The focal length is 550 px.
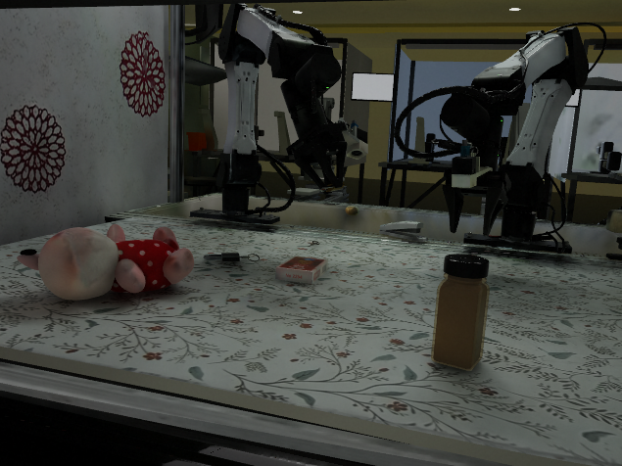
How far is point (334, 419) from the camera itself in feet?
1.458

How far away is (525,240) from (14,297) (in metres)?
0.878

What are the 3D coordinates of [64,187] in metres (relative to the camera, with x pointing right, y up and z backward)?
(-0.528, 0.097, -1.183)

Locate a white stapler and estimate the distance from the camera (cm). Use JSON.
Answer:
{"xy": [392, 226], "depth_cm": 120.4}

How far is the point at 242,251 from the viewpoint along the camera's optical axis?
39.85 inches

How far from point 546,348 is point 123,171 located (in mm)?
1098

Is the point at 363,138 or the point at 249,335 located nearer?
the point at 249,335

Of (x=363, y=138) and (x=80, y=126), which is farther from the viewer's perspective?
(x=80, y=126)

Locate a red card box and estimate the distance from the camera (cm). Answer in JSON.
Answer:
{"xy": [298, 268], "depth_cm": 82.3}

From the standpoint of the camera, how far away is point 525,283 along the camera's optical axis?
87.8cm

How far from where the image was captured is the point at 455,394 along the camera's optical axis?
0.488 metres

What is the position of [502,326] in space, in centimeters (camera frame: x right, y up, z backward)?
(23.3, -11.3, -67.0)

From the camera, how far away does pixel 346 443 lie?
0.421 m

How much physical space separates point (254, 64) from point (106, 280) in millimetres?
660

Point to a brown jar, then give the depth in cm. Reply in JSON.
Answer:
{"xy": [467, 345], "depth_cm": 52.9}

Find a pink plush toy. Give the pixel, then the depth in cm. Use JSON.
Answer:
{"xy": [140, 264], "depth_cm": 71.9}

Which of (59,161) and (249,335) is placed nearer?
(249,335)

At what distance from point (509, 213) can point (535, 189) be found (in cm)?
7.0

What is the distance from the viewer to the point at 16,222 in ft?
3.482

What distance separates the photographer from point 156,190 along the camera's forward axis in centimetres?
153.0

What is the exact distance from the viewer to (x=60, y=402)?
0.483 meters
